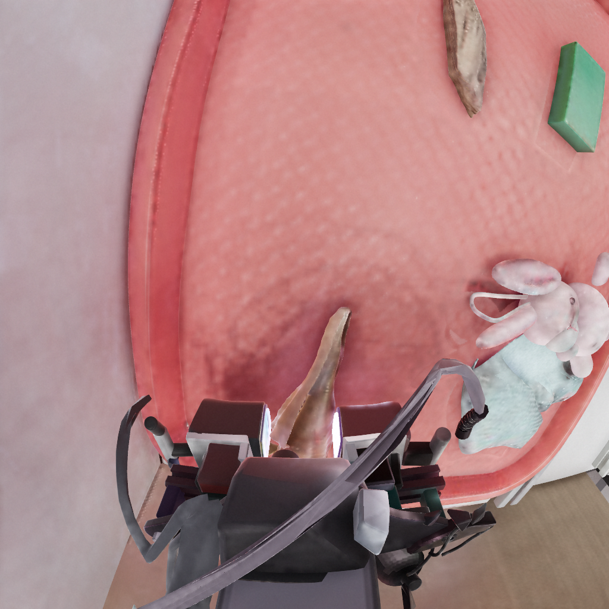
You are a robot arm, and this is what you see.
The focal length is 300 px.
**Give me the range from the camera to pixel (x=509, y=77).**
0.096 metres

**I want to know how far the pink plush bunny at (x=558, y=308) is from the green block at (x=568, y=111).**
0.099 metres

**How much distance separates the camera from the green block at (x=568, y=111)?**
0.087 metres

